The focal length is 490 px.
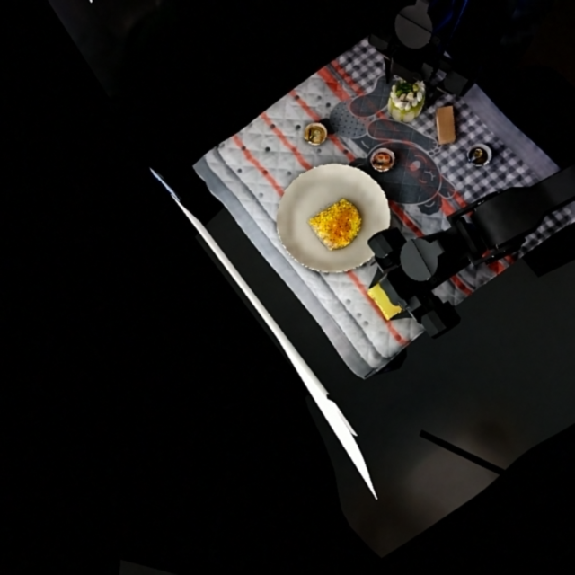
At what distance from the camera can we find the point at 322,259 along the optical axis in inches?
34.74

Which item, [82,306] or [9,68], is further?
[82,306]

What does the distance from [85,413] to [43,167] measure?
0.324 meters

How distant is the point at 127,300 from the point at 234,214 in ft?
0.872

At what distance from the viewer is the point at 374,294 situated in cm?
83.2

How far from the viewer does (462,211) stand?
65.5 centimetres

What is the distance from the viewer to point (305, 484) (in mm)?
570

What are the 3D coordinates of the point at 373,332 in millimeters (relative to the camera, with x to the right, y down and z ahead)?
(149, 79, 853)

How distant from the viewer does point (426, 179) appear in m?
0.889

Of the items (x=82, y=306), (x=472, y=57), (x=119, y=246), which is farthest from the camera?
(x=472, y=57)

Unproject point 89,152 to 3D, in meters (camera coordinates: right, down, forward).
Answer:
(-0.241, -0.164, 0.599)

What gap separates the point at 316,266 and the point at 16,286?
1.546ft

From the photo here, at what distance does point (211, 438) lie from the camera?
2.261 feet

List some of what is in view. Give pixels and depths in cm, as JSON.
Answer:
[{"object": "plate", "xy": [293, 213], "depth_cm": 90.3}, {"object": "light tan block", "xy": [444, 126], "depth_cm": 88.7}]

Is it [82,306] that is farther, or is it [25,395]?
[82,306]

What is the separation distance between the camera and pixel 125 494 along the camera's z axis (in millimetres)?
532

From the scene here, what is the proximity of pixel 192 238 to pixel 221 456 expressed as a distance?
600 mm

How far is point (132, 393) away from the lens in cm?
69.7
